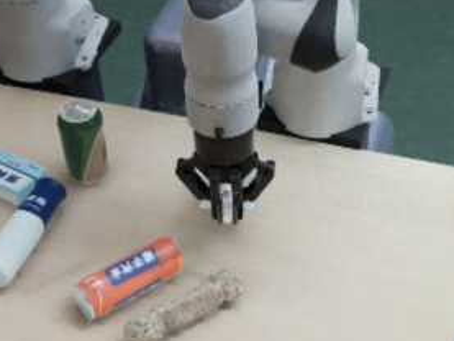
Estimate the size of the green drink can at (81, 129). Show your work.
Physical span: about 12.2 cm
Edges: (76, 100), (90, 181)
Span in the image = sqrt((90 - 76)^2 + (181 - 100)^2) = 82 px
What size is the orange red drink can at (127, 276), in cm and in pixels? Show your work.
Physical span: about 15.0 cm
Edges: (78, 304), (180, 248)
Span in the image = sqrt((180 - 78)^2 + (304 - 248)^2) = 116 px
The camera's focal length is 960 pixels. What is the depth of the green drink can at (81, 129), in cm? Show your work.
Depth = focal length * physical span / span in the image = 960 * 12.2 / 82 = 142.8 cm
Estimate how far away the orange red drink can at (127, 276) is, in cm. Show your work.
Depth = focal length * physical span / span in the image = 960 * 15.0 / 116 = 124.1 cm
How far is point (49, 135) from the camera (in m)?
1.530
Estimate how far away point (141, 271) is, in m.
1.249
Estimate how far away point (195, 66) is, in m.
1.096
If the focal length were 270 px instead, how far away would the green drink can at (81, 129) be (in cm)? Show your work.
Depth = focal length * physical span / span in the image = 270 * 12.2 / 82 = 40.2 cm
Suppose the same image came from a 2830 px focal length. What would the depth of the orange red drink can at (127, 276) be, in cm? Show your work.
Depth = focal length * physical span / span in the image = 2830 * 15.0 / 116 = 365.9 cm
